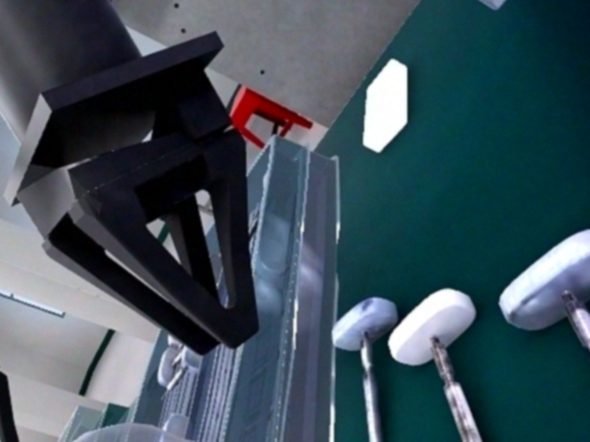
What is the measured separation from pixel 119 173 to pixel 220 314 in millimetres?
64

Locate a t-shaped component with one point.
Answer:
(417, 336)

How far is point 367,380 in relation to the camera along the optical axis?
0.239 metres

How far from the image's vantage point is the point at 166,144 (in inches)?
7.45

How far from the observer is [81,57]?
18.6 cm

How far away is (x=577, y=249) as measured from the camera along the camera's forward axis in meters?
0.154

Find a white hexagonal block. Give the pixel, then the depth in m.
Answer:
(389,117), 0.332 m

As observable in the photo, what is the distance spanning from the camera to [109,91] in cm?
16.6

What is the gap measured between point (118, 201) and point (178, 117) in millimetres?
39

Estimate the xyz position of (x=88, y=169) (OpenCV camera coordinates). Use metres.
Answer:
(-0.066, -0.016, 0.173)

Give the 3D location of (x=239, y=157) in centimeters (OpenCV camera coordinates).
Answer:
(-2.1, -2.3, 20.7)

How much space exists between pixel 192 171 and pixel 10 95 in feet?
0.219

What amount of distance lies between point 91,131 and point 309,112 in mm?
349

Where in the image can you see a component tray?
[315,309]

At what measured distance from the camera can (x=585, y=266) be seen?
0.155 meters

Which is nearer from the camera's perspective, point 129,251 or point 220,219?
point 129,251

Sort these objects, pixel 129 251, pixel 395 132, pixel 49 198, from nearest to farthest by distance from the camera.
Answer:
pixel 129 251
pixel 49 198
pixel 395 132

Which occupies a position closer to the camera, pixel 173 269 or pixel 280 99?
pixel 173 269

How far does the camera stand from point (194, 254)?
0.235 m

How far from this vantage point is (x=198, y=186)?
0.665 feet
